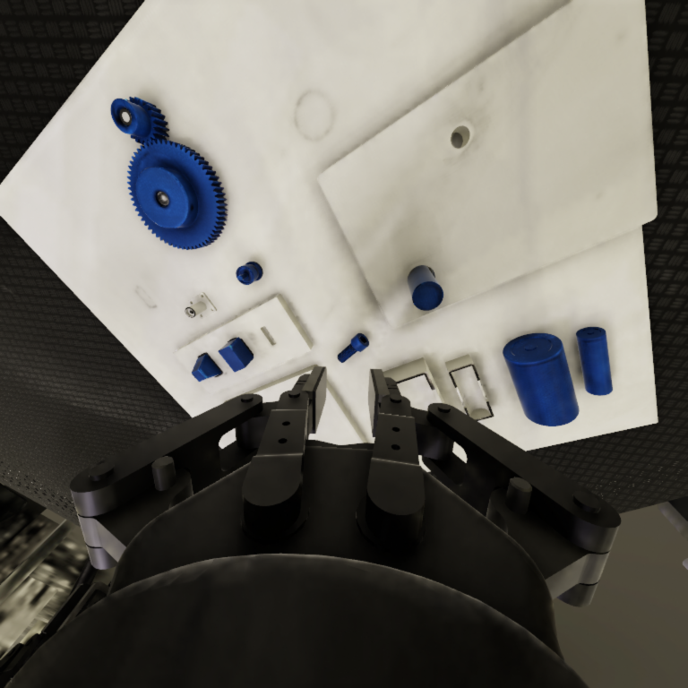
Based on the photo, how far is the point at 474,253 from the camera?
0.520 feet

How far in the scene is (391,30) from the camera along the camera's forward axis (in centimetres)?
13.0

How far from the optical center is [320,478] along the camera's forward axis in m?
0.07

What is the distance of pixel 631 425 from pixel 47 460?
67.4 cm

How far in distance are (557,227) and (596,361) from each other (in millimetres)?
97

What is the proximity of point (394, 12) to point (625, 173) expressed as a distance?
0.14 m

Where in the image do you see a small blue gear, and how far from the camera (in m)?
(152, 125), 0.154 m

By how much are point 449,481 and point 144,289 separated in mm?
253

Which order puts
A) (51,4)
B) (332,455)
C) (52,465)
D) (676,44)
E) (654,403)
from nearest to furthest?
(332,455)
(676,44)
(51,4)
(654,403)
(52,465)

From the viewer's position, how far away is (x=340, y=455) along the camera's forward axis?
0.08 m

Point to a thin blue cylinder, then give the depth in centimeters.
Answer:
[591,365], 18.1 centimeters

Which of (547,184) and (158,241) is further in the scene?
(158,241)

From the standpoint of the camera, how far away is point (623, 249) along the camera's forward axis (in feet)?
0.52

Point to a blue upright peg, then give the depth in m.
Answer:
(428, 286), 0.136 m

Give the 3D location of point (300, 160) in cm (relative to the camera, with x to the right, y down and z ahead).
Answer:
(-2.6, -11.1, 16.0)

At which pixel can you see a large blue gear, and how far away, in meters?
(173, 164), 0.162 meters

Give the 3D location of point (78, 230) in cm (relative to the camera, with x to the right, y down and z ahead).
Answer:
(-20.1, -8.6, 20.1)

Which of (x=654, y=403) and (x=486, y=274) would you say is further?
(x=654, y=403)

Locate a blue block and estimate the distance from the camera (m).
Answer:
(239, 358), 0.207 m

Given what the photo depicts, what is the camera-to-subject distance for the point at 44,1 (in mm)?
148

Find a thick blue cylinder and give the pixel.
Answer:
(551, 390)

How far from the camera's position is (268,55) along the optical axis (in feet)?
0.46

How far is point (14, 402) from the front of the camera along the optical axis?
0.32 metres
